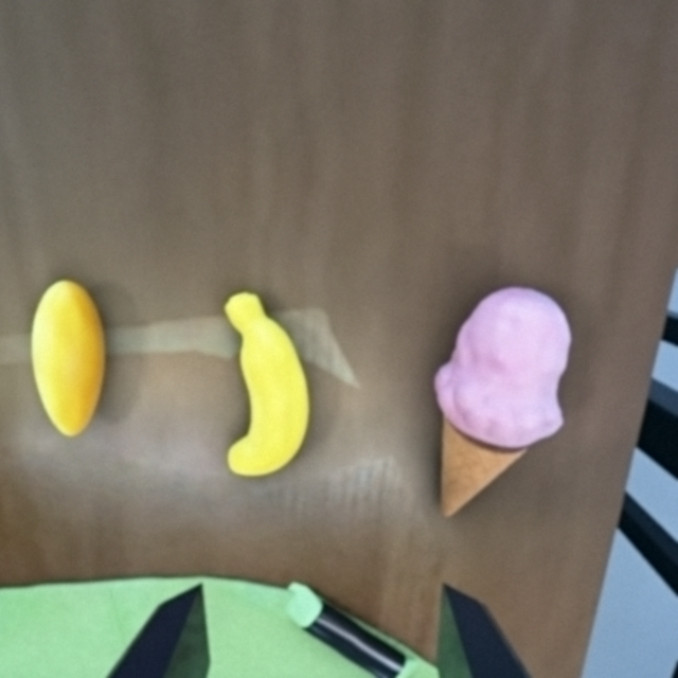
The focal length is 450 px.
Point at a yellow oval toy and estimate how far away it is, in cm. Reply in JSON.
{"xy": [73, 352], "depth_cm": 15.7}
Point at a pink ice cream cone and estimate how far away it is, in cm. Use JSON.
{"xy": [525, 325], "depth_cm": 14.1}
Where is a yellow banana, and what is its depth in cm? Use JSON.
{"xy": [270, 386], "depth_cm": 16.0}
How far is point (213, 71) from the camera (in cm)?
15.2
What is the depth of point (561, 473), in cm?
19.4
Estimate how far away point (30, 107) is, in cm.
15.5
